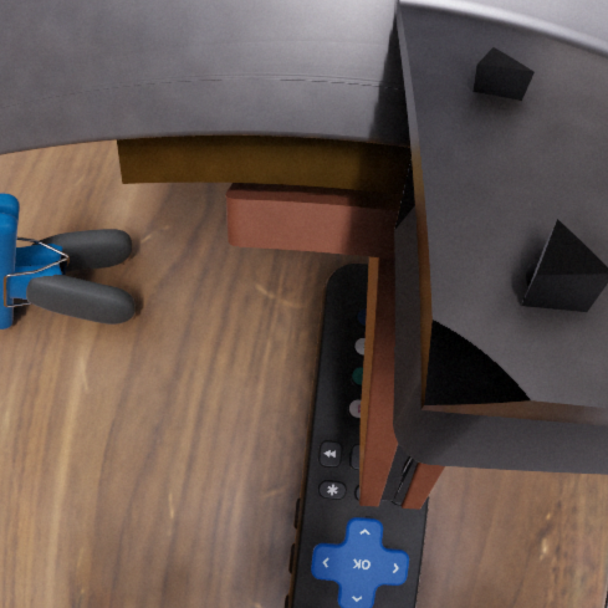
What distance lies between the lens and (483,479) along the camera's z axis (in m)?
0.15

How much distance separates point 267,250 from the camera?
180 mm

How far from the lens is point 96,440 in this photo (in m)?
0.15

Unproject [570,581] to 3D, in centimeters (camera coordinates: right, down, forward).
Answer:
(10.1, 9.8, 13.2)

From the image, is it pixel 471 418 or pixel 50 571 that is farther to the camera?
pixel 50 571

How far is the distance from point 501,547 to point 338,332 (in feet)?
0.31

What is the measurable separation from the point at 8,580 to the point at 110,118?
0.590 ft

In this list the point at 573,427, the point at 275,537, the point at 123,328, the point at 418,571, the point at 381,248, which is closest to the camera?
the point at 573,427

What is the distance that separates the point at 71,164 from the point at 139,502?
0.517 ft

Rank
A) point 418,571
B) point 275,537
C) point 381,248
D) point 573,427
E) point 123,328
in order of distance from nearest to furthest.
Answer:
1. point 573,427
2. point 381,248
3. point 418,571
4. point 275,537
5. point 123,328

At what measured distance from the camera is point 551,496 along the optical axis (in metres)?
0.14

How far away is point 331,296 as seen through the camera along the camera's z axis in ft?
0.50

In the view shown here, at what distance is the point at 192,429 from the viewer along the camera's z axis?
0.15m

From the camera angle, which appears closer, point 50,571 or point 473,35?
point 473,35

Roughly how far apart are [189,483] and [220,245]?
0.09 m

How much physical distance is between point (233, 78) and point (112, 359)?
146mm

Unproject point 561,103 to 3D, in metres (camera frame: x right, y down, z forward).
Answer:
(0.017, -0.014, 0.027)

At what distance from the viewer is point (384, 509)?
5.05 inches

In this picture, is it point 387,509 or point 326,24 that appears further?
point 387,509

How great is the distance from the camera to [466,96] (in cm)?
2.6

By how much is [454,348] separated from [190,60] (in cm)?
3.7

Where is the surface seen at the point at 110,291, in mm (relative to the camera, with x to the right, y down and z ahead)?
(-66, -6, 152)

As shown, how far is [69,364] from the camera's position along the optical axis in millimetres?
165
